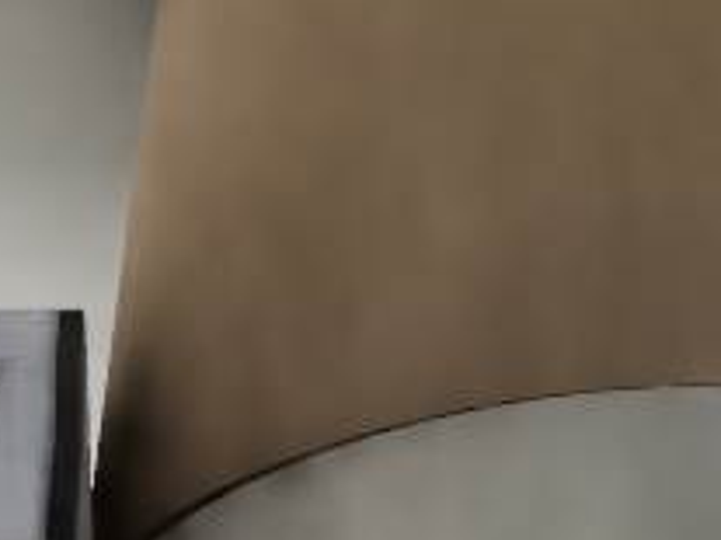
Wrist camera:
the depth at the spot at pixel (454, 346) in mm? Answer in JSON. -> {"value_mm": 136}
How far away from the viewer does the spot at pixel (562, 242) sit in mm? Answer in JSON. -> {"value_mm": 138}
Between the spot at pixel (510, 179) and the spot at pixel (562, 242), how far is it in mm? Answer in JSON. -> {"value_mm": 6}
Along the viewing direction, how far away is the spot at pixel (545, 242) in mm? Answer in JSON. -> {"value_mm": 138}
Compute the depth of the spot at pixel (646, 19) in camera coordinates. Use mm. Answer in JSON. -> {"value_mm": 147}
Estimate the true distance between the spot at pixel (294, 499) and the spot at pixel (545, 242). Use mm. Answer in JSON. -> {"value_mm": 22}
